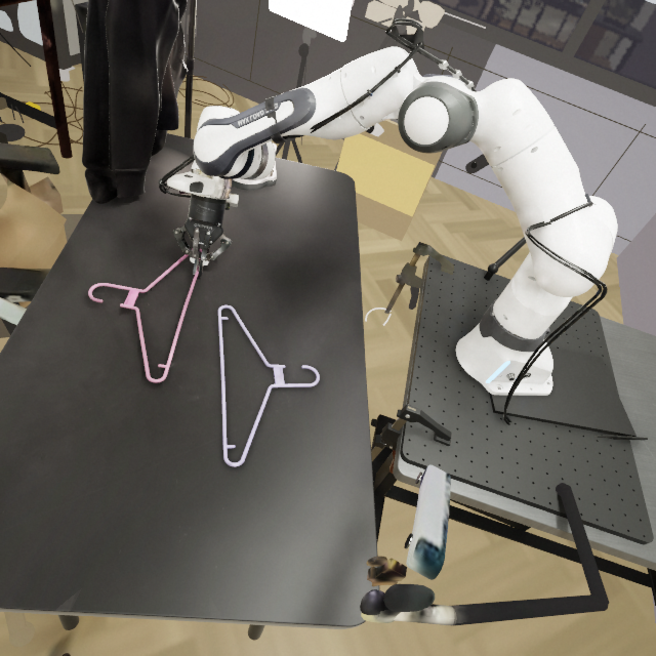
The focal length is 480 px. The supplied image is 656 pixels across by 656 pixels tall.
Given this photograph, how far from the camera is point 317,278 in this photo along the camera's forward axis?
1.23 m

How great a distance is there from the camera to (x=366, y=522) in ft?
2.75

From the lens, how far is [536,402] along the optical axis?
3.360ft

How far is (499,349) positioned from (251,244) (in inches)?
26.33

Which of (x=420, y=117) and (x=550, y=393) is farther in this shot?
(x=550, y=393)

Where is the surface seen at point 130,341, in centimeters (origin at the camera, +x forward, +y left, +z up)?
(96.9, 39.7, -2.8)

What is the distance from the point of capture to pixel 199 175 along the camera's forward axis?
100.6 centimetres

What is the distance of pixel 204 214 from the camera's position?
1.04 meters

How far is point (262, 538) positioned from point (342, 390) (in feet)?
1.13

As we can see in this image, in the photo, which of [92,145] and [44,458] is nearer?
[44,458]

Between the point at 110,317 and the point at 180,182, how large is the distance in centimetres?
31.2

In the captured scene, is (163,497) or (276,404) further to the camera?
(276,404)

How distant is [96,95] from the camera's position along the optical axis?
1.11m

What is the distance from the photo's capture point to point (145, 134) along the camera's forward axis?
1.14 metres

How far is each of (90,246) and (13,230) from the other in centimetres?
37.1

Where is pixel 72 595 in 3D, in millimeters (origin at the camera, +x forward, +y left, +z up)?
(670, 356, -371)

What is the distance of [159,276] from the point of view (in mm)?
1105
